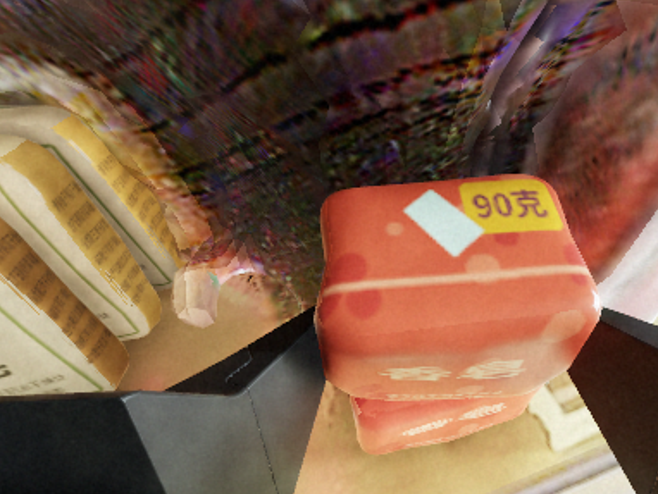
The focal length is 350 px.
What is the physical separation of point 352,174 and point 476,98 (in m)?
0.052

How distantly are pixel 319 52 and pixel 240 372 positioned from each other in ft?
0.275

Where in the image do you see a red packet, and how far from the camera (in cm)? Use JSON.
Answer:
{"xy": [429, 250], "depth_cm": 7.8}

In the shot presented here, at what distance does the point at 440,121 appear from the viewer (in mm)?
109

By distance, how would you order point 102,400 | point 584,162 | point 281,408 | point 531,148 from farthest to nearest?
point 531,148 > point 584,162 > point 281,408 > point 102,400

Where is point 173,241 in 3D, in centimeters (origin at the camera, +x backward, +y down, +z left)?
(-25.3, -0.1, 9.3)

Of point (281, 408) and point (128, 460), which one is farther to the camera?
point (281, 408)

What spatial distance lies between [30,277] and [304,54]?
0.155m

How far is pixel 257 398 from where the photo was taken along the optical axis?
0.218 feet

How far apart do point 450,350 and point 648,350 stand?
3.9 centimetres

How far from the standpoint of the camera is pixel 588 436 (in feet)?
0.470

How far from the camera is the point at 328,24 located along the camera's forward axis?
9.3 centimetres

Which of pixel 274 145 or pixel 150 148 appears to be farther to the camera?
pixel 150 148

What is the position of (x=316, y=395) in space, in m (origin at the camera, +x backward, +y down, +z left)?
(-0.092, 0.040, 0.001)

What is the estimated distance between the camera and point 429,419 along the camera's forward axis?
0.407ft

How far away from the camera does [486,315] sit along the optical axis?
0.215 ft

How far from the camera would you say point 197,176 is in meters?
0.229

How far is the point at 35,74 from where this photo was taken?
0.591 ft
